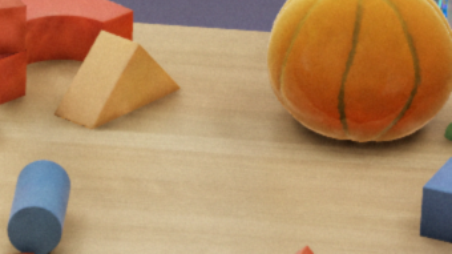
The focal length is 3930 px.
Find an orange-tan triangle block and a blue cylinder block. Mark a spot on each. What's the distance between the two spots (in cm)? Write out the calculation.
Orange-tan triangle block: at (130, 76), depth ≈ 292.3 cm
Blue cylinder block: at (52, 196), depth ≈ 271.6 cm
Gap across the image ≈ 10.0 cm
Depth gap = 292.3 − 271.6 = 20.7 cm
Straight-line distance = √(gap across the image² + depth gap²) = √(10.0² + 20.7²) = 23.0 cm
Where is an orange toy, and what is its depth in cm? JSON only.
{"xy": [327, 41], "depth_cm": 285.8}
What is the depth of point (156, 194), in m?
2.804
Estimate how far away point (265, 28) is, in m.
3.375
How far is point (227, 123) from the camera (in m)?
2.921
